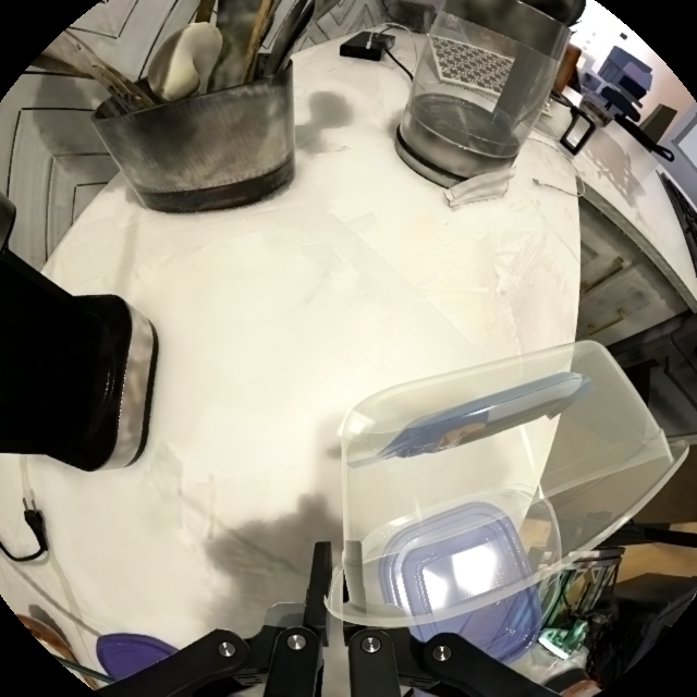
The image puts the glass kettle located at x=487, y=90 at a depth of 17.0 centimetres.
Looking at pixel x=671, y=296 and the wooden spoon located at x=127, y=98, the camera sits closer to the wooden spoon located at x=127, y=98.
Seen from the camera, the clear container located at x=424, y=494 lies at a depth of 6.4 centimetres.
